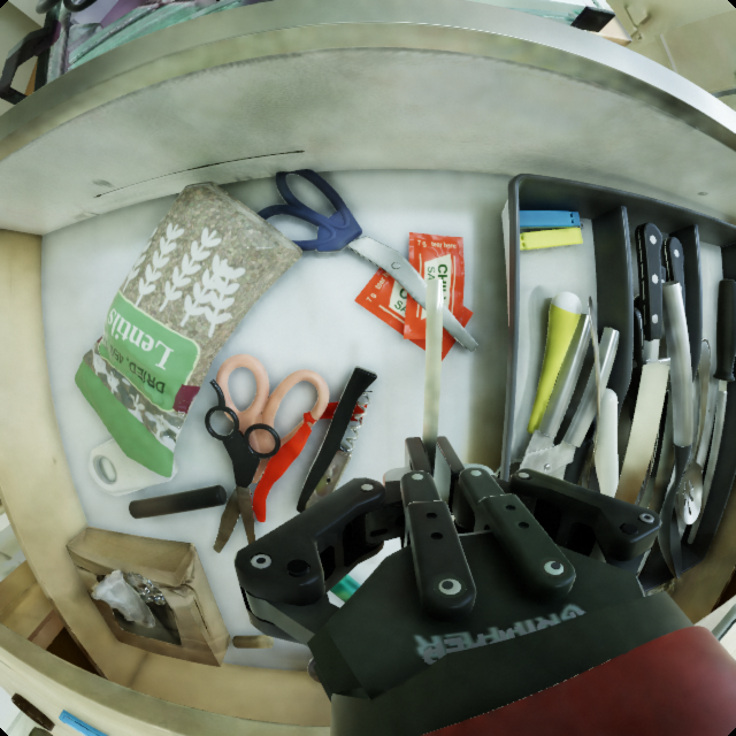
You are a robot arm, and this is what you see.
Looking at this photo, would you say the spot at (338, 520) is nearer to the camera than the pink-handled scissors @ (259, 404)?
(a) No
(b) Yes
(b) Yes
Looking at this photo, would you say the bag @ (144, 349) is nearer to the camera than the black corkscrew @ (323, 476)?
(a) No
(b) Yes
(b) Yes
Looking at this photo, would you say the black scissors @ (248, 458) is nearer to the camera than the spot at (201, 200)?
(a) Yes
(b) No
(b) No
